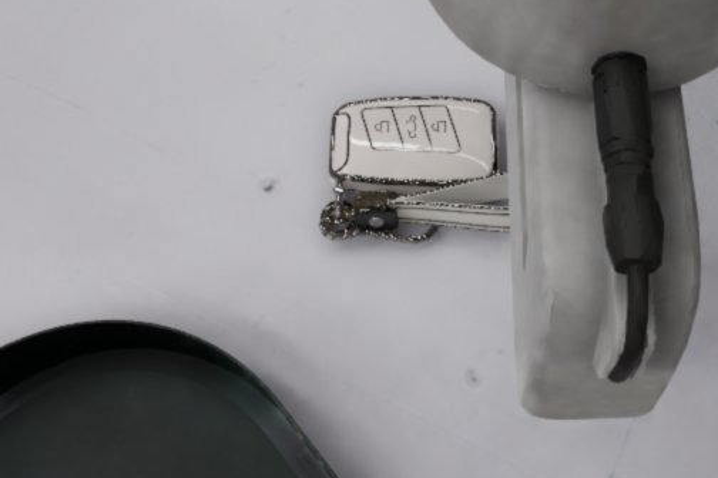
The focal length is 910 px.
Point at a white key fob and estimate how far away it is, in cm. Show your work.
Position in the image: (416, 138)
Edges: (329, 170), (498, 170)
Apparent span = 498 - 329 = 169 px
True span ≈ 6.7 cm
Depth = focal length * true span / apparent span = 910 * 6.7 / 169 = 36.1 cm
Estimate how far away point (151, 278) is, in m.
0.354
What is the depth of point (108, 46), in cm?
39.8
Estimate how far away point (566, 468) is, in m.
0.326
